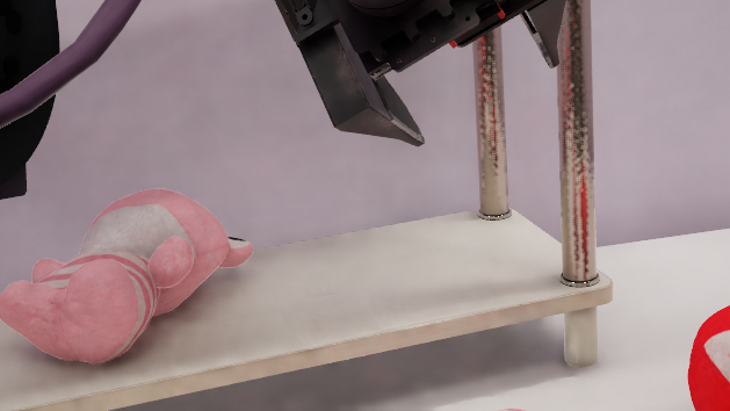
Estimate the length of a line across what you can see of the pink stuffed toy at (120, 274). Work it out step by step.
Physical size ≈ 15.4 cm
Endpoints: (31, 342), (208, 210)
Size in pixels = √((208 - 31)² + (342 - 210)²) = 221 px
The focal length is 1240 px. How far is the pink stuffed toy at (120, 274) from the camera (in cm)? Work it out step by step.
Distance from the camera = focal length · physical size / size in pixels = 1240 · 15.4 / 221 = 86.4 cm
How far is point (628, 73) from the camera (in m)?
1.120
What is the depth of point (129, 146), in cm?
104.0
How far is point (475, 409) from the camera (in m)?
0.864
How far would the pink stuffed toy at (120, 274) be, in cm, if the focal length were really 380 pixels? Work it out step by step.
Distance from the camera = focal length · physical size / size in pixels = 380 · 15.4 / 221 = 26.5 cm
